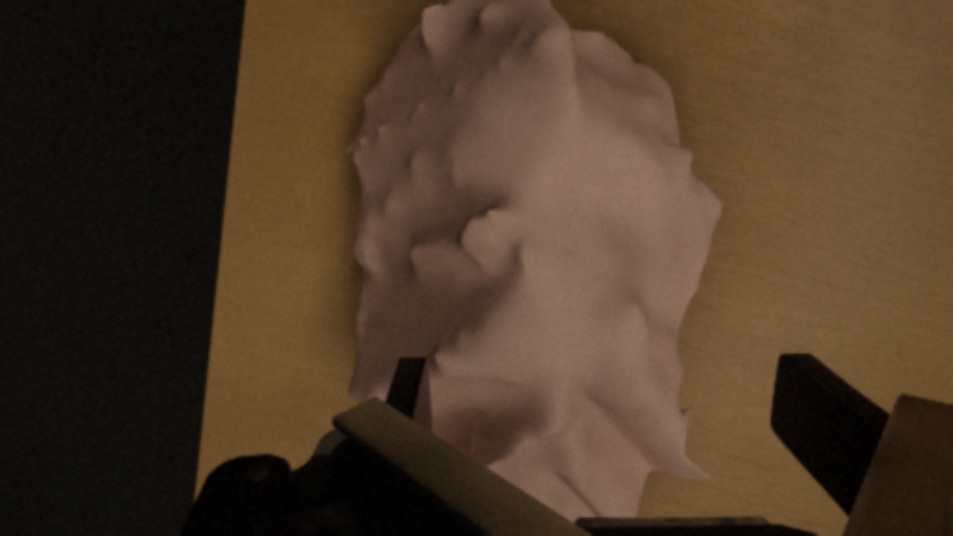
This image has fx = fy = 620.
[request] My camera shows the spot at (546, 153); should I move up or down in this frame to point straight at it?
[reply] Going by the hand-eye camera, the hand must shift toward the spot at (546, 153) up.
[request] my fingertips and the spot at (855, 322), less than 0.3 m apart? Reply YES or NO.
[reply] YES
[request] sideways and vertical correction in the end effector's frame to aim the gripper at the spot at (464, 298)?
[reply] The in-plane displacement from the gripper axis to the spot at (464, 298) amounts to 0.039 m left and 0.013 m down.
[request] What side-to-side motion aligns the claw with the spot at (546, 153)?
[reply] Taken left-right from the claw, the spot at (546, 153) is located 0.008 m left.
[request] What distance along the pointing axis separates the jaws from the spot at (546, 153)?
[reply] To be level with the spot at (546, 153), the gripper must still advance 0.079 m.
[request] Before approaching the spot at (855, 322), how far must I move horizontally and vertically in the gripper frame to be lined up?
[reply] To center the spot at (855, 322) on the tool axis, the gripper moves 0.179 m right and 0.058 m down.
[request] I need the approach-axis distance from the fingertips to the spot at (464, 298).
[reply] The axial distance from the jaws to the spot at (464, 298) is 0.085 m.
